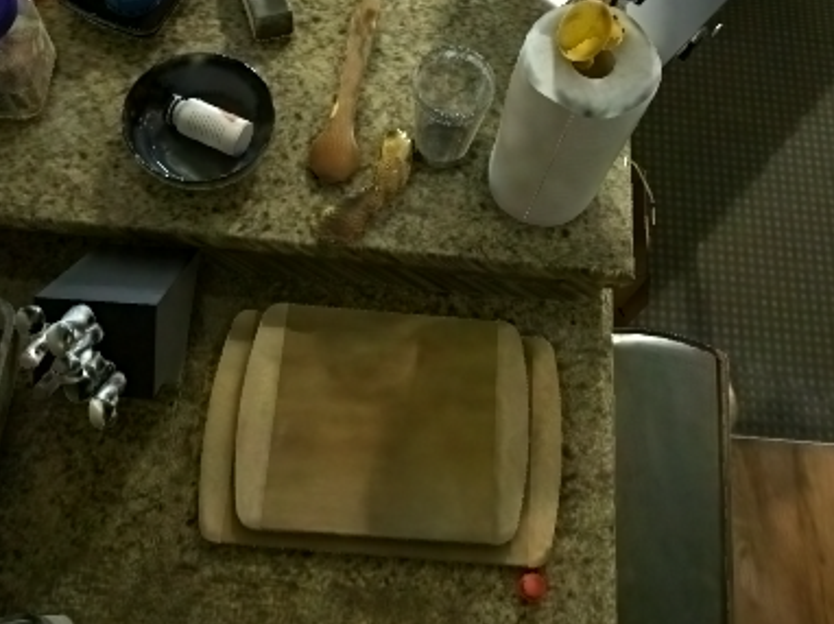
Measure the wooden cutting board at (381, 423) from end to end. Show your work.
True span ≈ 36.3 cm
Edges: (238, 414), (528, 434)
Span in pixels = √((528 - 238)² + (434 - 414)²) = 291 px
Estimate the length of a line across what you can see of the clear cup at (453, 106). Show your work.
True span ≈ 9.5 cm
Edges: (413, 106), (492, 106)
Span in pixels = 492 - 413 = 79 px
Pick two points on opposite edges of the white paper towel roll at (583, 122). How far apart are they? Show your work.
True span ≈ 15.0 cm
Edges: (511, 81), (624, 146)
Span in pixels = √((624 - 511)² + (146 - 81)²) = 130 px
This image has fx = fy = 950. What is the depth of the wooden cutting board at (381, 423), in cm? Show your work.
Distance from the camera = focal length · true span / span in pixels = 950 · 36.3 / 291 = 118.5 cm
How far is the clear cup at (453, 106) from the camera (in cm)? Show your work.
Distance from the camera = focal length · true span / span in pixels = 950 · 9.5 / 79 = 114.2 cm
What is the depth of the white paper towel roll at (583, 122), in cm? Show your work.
Distance from the camera = focal length · true span / span in pixels = 950 · 15.0 / 130 = 109.6 cm
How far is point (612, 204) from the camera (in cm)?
126.7
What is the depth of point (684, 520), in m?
1.42
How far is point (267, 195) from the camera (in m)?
1.22
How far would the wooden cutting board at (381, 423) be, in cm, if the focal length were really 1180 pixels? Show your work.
Distance from the camera = focal length · true span / span in pixels = 1180 · 36.3 / 291 = 147.2 cm
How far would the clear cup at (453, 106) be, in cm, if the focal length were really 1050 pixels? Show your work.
Distance from the camera = focal length · true span / span in pixels = 1050 · 9.5 / 79 = 126.3 cm
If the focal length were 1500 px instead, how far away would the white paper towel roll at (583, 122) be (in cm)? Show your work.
Distance from the camera = focal length · true span / span in pixels = 1500 · 15.0 / 130 = 173.1 cm
